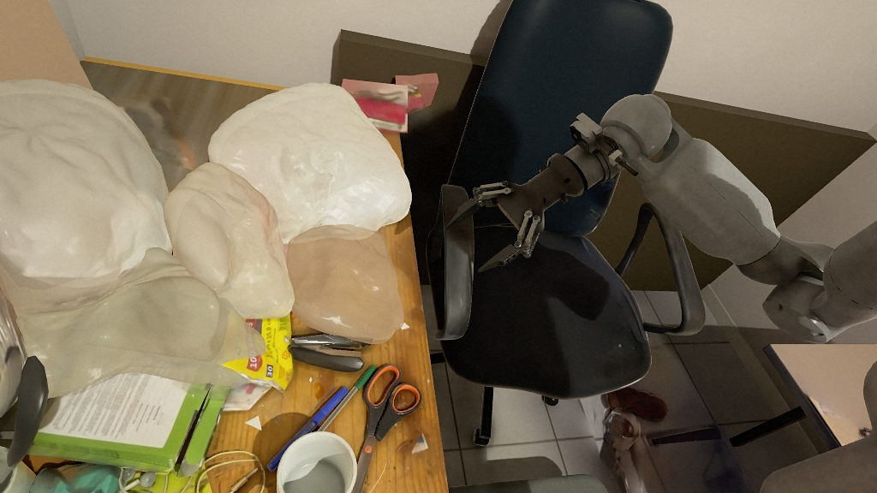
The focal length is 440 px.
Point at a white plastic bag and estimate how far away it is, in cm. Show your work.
Location: (305, 159)
Endpoints: (257, 99), (359, 226)
Size in the image = sqrt((359 - 257)^2 + (226 - 99)^2) = 163 px
Real size ≈ 28.7 cm
Depth = focal length * real size / size in the image = 440 * 28.7 / 163 = 77.5 cm
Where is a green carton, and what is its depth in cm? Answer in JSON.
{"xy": [112, 409], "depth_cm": 49.1}
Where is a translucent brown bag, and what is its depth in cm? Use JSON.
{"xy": [343, 302], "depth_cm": 66.8}
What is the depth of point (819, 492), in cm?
38.5
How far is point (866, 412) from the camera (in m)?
0.898
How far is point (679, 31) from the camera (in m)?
1.169
